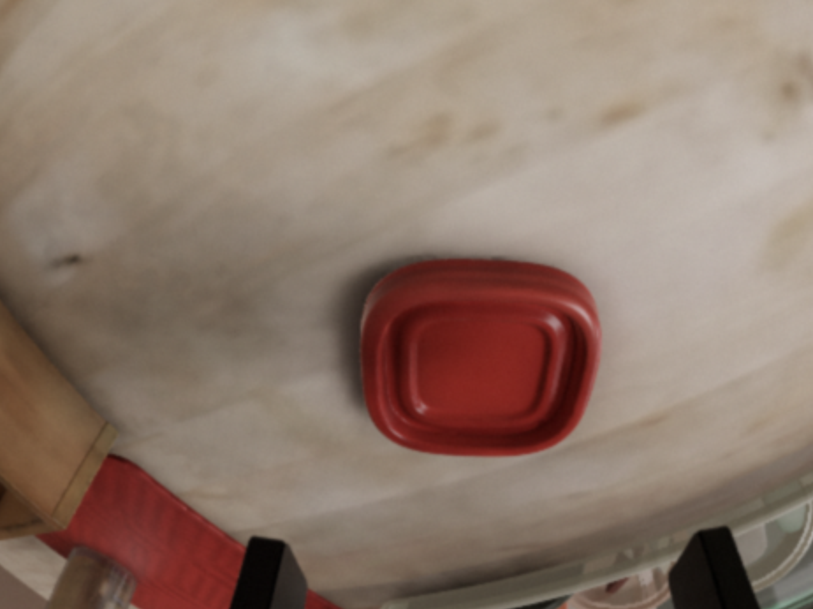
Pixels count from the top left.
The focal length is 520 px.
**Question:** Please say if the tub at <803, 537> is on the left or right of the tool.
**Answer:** right

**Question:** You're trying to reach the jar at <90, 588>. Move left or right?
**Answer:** left

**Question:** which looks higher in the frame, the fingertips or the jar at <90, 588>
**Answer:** The fingertips.

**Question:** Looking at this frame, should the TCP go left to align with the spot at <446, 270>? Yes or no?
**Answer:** Yes.

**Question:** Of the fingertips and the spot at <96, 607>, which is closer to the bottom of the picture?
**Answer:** The spot at <96, 607>.

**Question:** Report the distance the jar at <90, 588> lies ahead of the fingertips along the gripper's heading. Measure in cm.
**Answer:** 2.9

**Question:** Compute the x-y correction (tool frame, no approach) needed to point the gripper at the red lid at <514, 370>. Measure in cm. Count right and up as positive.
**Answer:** +0.9, +0.1

